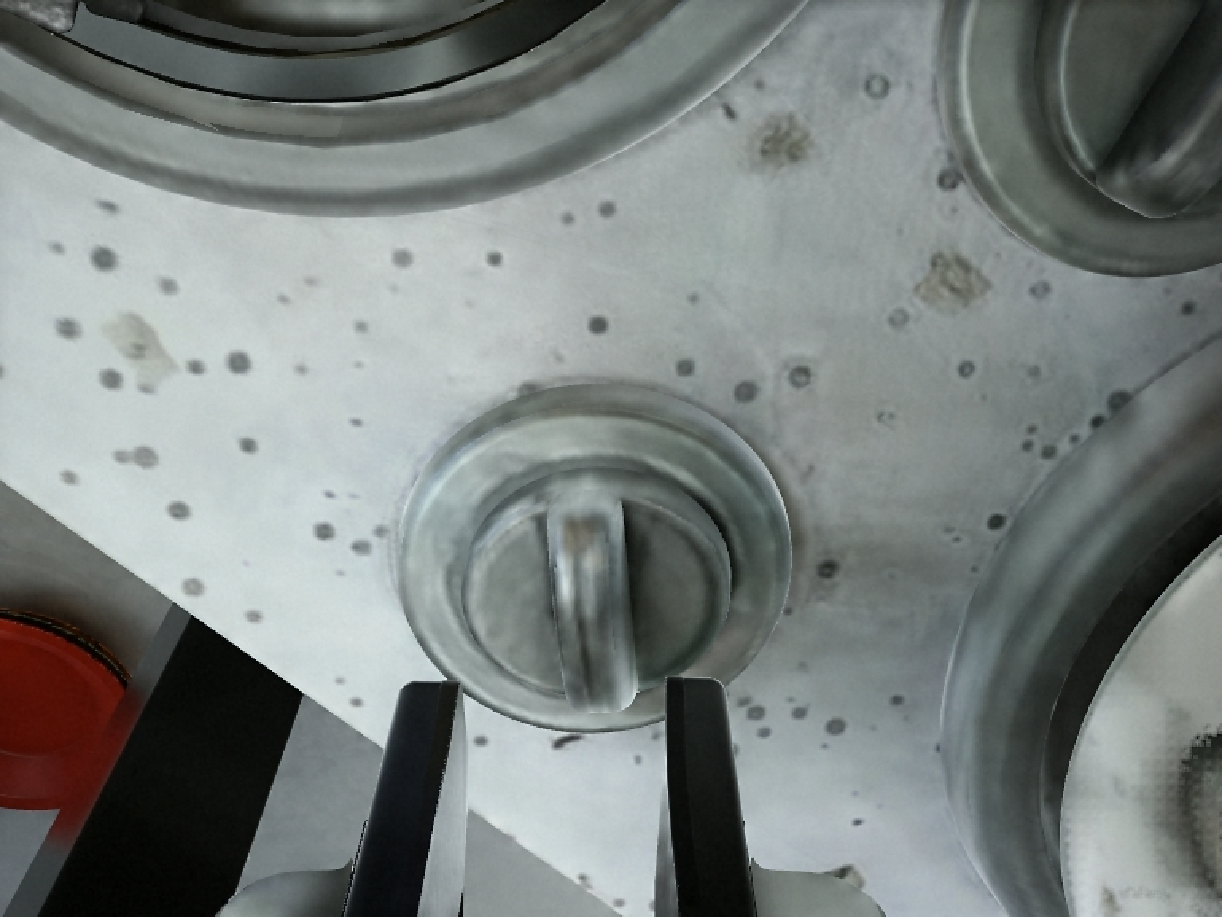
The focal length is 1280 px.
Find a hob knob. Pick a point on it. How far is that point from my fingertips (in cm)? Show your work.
Where the fingertips would meet: pixel (561, 750), depth ≈ 14.7 cm
Hob knob: pixel (599, 605), depth ≈ 15.5 cm
Forward = object depth - fingertip depth = 15.5 - 14.7 = 0.8 cm
Right of the fingertips ≈ 0.4 cm
Down from the fingertips ≈ -1.6 cm
Total distance = √(forward² + right² + down²) = √(0.8² + 0.4² + (-1.6)²) = 1.8 cm
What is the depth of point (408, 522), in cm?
16.8
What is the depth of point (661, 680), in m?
0.17
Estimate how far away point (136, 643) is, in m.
0.88
